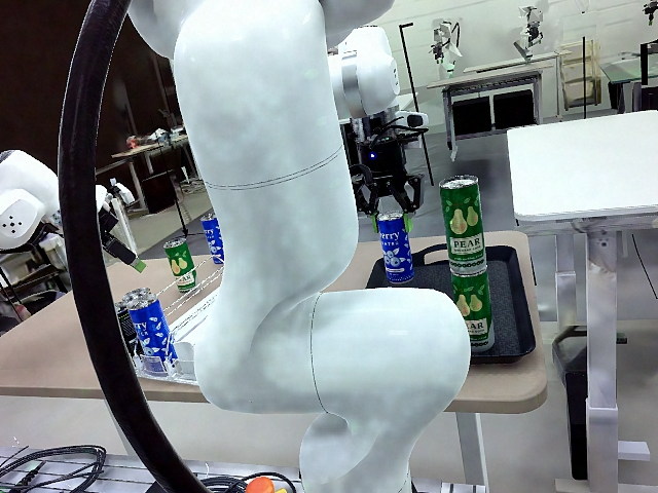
Is the green soda can at x=469, y=234 more in the foreground than the blue water can at x=402, y=255?
Answer: yes
Is the point at x=176, y=247 more in the foreground than the point at x=443, y=449?
Answer: yes
Is the point at x=469, y=244 more in the foreground than the point at x=304, y=156?
Answer: no
